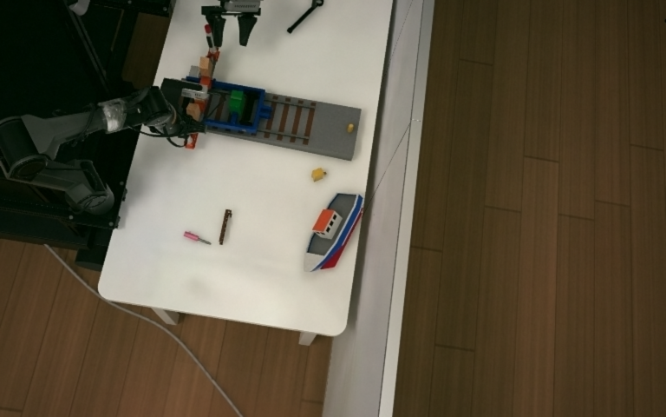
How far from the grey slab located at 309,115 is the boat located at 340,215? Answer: 0.9 feet.
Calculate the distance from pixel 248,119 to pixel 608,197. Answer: 5.4 feet.
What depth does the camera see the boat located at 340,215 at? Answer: 5.2 feet.
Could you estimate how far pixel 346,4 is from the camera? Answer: 6.0 feet.
